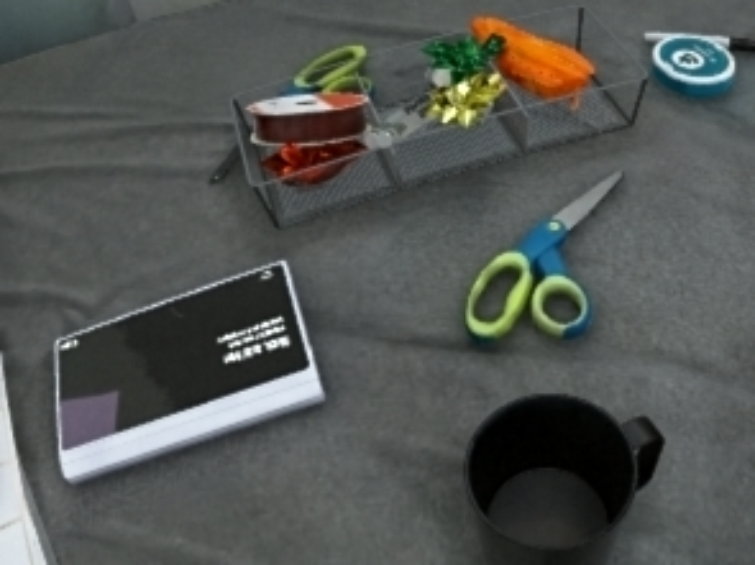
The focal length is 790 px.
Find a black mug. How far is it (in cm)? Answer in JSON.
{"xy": [518, 476], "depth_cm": 44.8}
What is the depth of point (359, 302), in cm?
56.9
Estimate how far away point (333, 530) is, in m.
0.473
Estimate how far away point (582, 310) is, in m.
0.536
